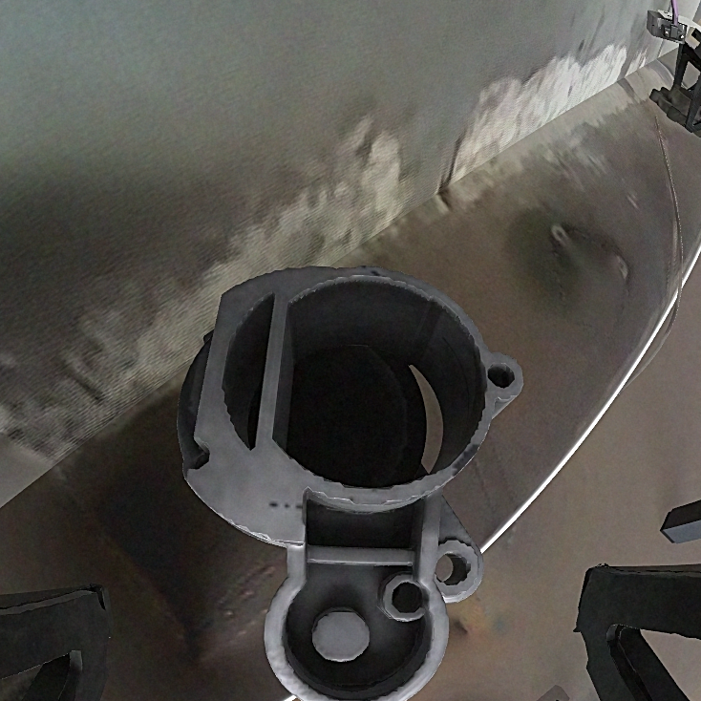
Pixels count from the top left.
**Checking: how far is the surface at (179, 417) from the surface at (258, 473)? Reply in plain English.**
Looks like 40 mm.

**What depth would a depth sensor at the camera report for the surface at (259, 428)? Reply in plain English.**
About 119 mm.

**How far away from the viewer does the surface at (258, 473) sit? Reply in plain English.**
Looks like 113 mm.

**Which of the surface at (340, 508) and the surface at (398, 691) is at the greater distance from the camera? Reply in plain English.**
The farther one is the surface at (340, 508).

**Depth reading at the surface at (466, 383)? Reply in plain English.**
Depth: 148 mm.

**Along the viewing direction, how far away is the surface at (179, 417)? Reply in plain English.**
I'd say 134 mm.

